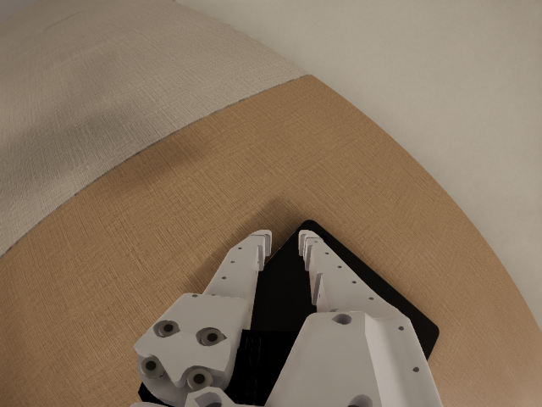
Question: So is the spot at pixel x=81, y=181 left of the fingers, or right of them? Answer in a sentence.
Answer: In the photo, the spot at pixel x=81, y=181 is found to the left of the gripper.

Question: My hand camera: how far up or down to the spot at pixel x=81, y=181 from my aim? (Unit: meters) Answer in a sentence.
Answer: On the wrist cam picture, the spot at pixel x=81, y=181 is away from where the fingers aim, vertically, by 0.010 m up.

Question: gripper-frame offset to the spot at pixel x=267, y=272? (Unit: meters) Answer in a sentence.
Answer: Measured from the fingertips in the gripper frame, the spot at pixel x=267, y=272 lies 0.004 m left, 0.038 m down and 0.015 m forward.

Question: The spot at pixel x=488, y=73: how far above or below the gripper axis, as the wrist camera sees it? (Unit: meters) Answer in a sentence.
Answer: The gripper's vertical error to the spot at pixel x=488, y=73, expressed in its own frame, is 0.116 m up.

